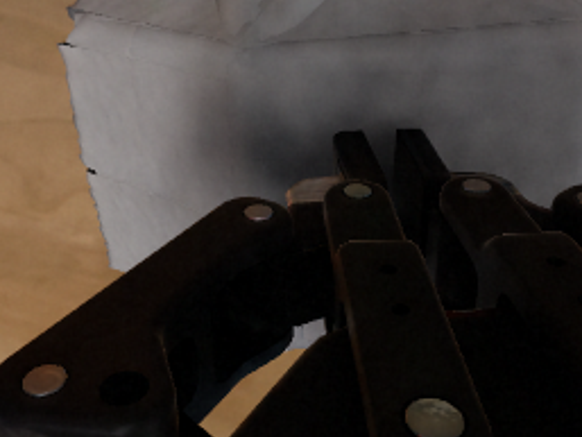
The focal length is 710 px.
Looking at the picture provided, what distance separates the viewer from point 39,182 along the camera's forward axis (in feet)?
1.10

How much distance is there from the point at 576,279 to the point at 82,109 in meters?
0.14

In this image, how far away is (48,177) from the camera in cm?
33.6

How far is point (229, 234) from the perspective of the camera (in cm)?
11.5

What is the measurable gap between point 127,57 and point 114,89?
0.01 meters

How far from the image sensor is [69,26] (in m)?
0.30

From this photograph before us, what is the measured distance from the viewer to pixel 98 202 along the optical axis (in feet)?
0.69

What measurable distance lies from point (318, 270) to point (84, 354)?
0.05 m

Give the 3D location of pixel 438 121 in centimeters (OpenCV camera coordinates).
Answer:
(3.2, -2.2, 15.8)

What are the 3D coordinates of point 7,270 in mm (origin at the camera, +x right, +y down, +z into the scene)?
(-145, 27, 359)

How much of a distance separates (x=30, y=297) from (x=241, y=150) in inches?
9.87

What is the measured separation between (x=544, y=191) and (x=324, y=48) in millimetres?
63

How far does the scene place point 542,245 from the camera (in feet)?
0.34

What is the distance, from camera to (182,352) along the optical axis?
4.36 inches

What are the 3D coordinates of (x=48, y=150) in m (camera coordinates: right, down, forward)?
(-0.115, -0.032, 0.329)

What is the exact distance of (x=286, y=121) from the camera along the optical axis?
155 millimetres

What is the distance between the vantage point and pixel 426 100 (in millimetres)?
155
